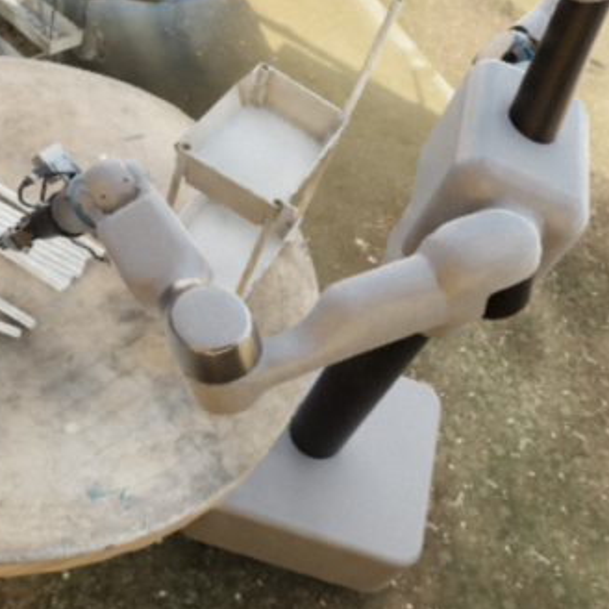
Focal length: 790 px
1. What's the z-distance of the white tray at (228,141) from the camera? Use feet. Return JSON.
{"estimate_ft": 4.3}
2. If I'm looking through this camera, how far away is the spot at pixel (67,193)? Use feet. Return JSON.
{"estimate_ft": 3.7}
3. Need depth of the spot at pixel (426,295) from the camera. Use feet. Return JSON.
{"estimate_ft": 2.9}
4. Find the distance between the spot at pixel (62,265) and the camera. Use feet. Return JSON.
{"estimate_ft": 4.5}
5. Give me the depth of the spot at pixel (241,221). Use feet. Return JSON.
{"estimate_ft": 5.1}
6. Along the viewing direction, how far away is the spot at pixel (393,245)? Use feet. Return JSON.
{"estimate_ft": 4.2}
7. Order the spot at pixel (552,182) and the spot at pixel (15,237) by distance to the camera: which is closest? Return JSON.
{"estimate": "spot at pixel (552,182)"}
8. Determine the distance from the white tray at (228,141) to the spot at pixel (15,237). Use feet. Return JSON.
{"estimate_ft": 1.2}
